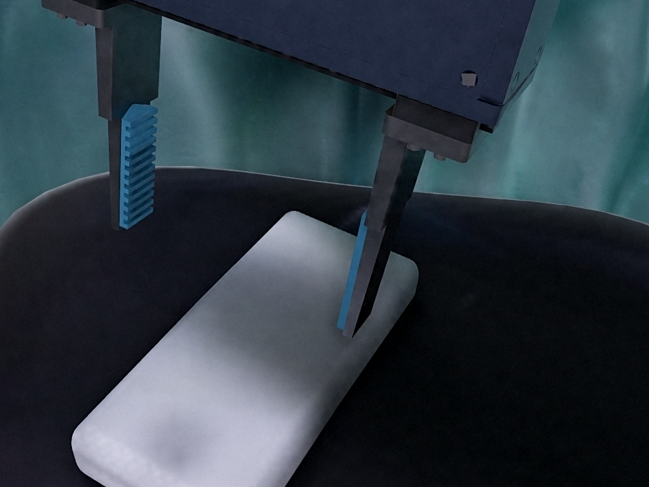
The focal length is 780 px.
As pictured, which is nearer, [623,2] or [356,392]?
[356,392]

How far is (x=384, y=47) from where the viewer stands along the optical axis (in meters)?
0.205

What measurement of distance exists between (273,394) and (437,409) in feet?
0.241

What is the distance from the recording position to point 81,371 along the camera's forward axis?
32.3cm

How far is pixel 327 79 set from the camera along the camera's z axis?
483 millimetres

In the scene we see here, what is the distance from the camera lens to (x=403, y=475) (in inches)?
11.73

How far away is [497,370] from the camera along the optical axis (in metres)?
0.338

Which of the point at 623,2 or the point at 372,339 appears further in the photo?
the point at 623,2

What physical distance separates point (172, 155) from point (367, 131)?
0.436 ft

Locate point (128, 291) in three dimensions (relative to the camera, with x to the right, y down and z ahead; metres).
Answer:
(-0.088, 0.022, 0.354)

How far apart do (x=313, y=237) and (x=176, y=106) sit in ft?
0.652

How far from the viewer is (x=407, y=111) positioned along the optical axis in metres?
0.213

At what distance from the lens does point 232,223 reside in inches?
15.31

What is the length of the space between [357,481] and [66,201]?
208mm

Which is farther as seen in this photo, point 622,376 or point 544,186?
point 544,186

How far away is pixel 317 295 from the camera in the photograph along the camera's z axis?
1.070 ft

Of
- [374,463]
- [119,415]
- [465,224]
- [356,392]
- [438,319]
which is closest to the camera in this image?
[119,415]

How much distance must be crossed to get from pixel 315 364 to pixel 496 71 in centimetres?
14.6

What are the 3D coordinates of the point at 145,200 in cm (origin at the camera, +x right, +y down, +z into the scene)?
(-7.1, -1.7, 30.9)

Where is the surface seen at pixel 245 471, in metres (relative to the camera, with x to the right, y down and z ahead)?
(-0.027, 0.077, 0.266)

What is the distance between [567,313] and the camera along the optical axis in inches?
14.45

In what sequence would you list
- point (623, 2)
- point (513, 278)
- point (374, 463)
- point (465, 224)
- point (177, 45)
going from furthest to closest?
point (177, 45) > point (623, 2) > point (465, 224) > point (513, 278) > point (374, 463)

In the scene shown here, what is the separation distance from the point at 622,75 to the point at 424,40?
319 mm
